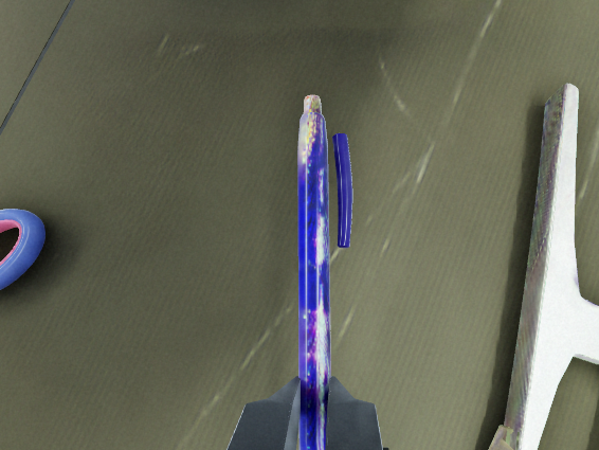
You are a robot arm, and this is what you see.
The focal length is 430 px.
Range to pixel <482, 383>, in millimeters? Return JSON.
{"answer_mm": 191}
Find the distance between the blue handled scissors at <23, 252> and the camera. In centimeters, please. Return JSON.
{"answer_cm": 20.6}
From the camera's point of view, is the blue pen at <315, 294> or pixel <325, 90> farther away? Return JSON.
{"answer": "pixel <325, 90>"}
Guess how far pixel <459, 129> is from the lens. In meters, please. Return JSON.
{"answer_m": 0.219}
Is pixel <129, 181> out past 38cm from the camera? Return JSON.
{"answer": false}
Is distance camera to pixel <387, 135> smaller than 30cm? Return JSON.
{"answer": true}
